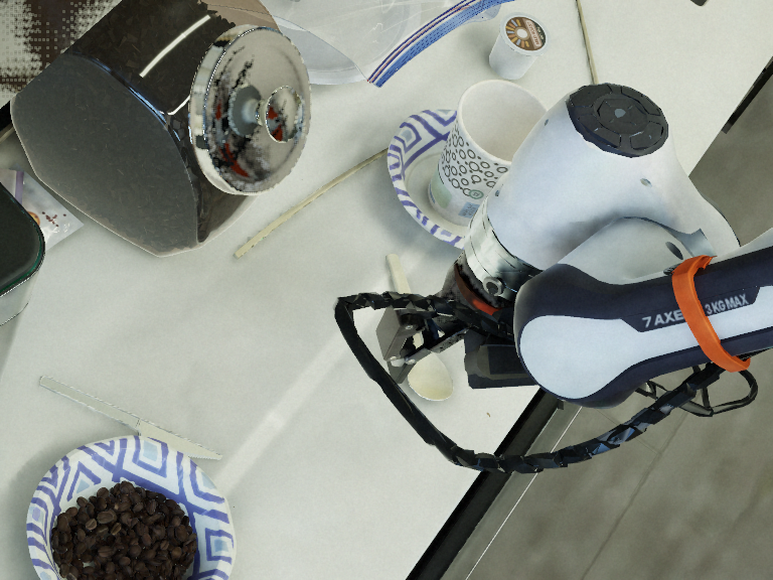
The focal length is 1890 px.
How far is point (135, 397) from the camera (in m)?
1.455
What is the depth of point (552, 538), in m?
2.539
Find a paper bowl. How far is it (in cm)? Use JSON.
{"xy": [176, 473], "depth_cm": 139.8}
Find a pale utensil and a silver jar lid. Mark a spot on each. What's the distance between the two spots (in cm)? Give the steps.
Pale utensil: pixel (109, 411), depth ≈ 143.8 cm
Silver jar lid: pixel (236, 133), depth ≈ 141.5 cm
Offset in the image plane ≈ 23.2 cm
Depth offset = 143.8 − 141.5 = 2.3 cm
Straight-line distance = √(offset in the image plane² + depth offset²) = √(23.2² + 2.3²) = 23.3 cm
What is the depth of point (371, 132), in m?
1.671
